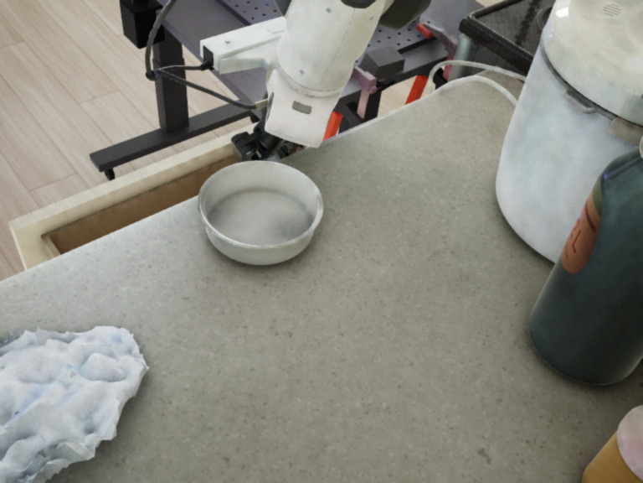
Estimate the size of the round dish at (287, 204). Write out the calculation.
Actual span ≈ 13.3 cm
Opposite edges: (198, 212), (322, 212)
Apparent span = 322 - 198 = 124 px
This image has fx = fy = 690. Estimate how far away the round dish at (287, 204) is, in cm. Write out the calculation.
Depth = focal length * actual span / apparent span = 690 * 13.3 / 124 = 74.0 cm
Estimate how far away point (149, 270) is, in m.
0.734
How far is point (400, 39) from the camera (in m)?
1.263
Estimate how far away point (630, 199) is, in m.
0.545
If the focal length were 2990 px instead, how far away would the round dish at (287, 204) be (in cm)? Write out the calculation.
Depth = focal length * actual span / apparent span = 2990 * 13.3 / 124 = 320.7 cm
